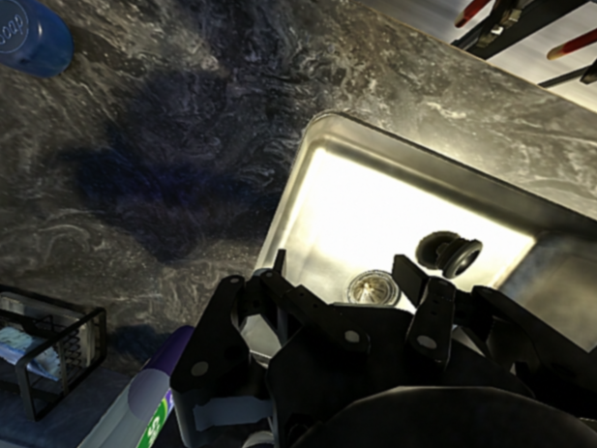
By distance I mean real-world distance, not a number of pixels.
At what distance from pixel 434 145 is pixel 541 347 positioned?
0.202 metres

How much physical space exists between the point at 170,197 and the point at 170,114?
3.82 inches

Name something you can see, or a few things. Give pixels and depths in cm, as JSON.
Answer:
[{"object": "sponge caddy", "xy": [52, 340], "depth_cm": 23.8}, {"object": "sink strainer", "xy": [373, 288], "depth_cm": 44.5}, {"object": "black round stopper", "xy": [458, 255], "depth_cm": 33.0}]

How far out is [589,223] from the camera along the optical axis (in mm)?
243

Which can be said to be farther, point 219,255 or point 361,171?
point 361,171

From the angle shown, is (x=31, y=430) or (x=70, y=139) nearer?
(x=70, y=139)

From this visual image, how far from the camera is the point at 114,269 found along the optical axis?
0.904ft

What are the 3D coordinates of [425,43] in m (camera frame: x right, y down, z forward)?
(0.123, -0.174, 0.185)

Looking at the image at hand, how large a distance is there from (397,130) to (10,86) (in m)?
0.441

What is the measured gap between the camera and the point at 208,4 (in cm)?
18.3

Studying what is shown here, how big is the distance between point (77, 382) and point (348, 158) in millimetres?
576

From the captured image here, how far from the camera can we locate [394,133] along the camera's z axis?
8.21 inches

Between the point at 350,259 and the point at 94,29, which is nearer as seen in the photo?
the point at 94,29

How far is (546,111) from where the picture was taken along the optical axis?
0.197 meters

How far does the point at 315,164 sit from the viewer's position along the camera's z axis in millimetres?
357

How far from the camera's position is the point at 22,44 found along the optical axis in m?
0.174

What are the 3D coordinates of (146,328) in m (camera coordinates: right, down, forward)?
(-0.250, 0.173, 0.306)

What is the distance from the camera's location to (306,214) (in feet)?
1.267
